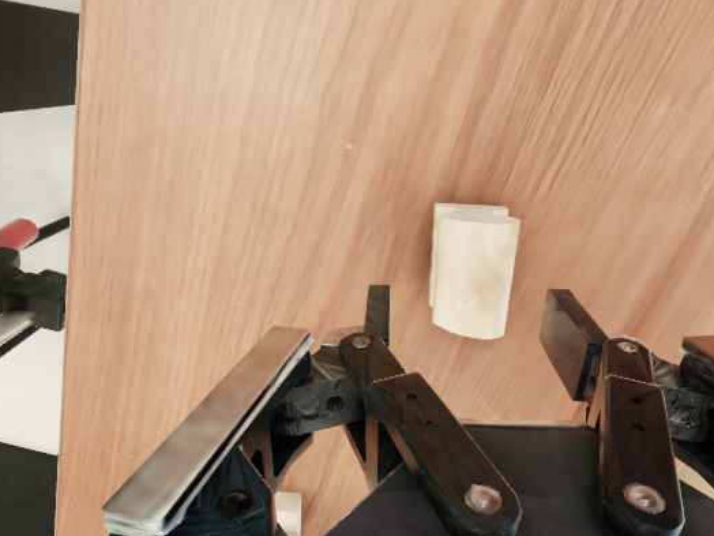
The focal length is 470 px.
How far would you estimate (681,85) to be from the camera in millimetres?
177

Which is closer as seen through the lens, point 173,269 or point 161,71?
point 161,71

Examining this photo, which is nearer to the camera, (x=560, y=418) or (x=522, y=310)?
(x=522, y=310)

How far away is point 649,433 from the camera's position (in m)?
0.081

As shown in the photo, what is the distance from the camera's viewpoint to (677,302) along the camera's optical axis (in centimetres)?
21.0

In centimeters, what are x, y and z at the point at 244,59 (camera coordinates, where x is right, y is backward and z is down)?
(-4.1, -18.7, -7.7)

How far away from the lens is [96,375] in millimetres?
247

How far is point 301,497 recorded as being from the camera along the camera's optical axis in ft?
0.891

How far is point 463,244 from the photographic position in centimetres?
17.5

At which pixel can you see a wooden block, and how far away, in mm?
(476, 273), 178 mm

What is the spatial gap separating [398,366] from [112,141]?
0.522ft

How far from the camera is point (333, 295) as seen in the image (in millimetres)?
221

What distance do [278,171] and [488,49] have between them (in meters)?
0.095

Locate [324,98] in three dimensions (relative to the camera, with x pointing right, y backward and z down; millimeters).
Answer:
(-11, -190, -65)

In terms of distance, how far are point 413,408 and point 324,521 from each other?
0.754ft

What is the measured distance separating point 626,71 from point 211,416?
0.619 ft

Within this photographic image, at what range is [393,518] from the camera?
0.074 meters

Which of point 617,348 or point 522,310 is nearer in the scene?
point 617,348
